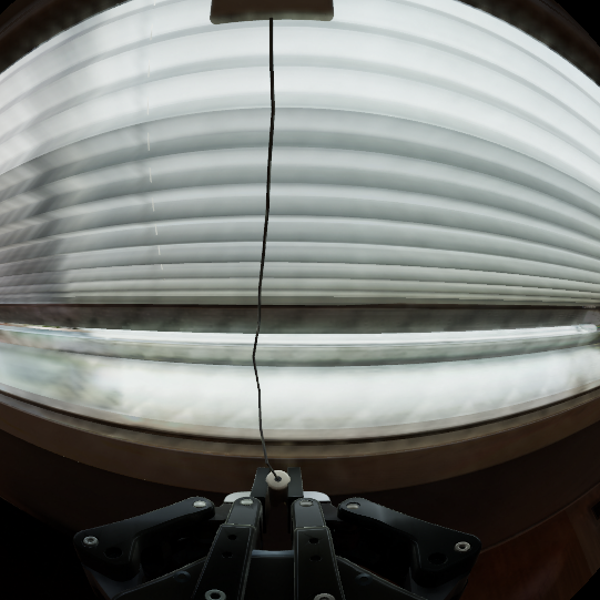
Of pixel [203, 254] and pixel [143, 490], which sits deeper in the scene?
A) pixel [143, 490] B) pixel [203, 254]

A)

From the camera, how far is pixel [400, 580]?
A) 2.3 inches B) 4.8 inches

A)

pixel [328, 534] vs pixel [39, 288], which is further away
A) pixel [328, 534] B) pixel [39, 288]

B)

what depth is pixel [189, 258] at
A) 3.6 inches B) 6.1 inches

B)

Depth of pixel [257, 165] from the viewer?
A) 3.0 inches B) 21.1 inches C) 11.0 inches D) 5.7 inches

D)

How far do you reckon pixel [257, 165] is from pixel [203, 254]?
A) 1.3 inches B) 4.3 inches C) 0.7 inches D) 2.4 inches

D)

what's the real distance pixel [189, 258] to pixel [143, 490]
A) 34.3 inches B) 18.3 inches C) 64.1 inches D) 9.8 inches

D)

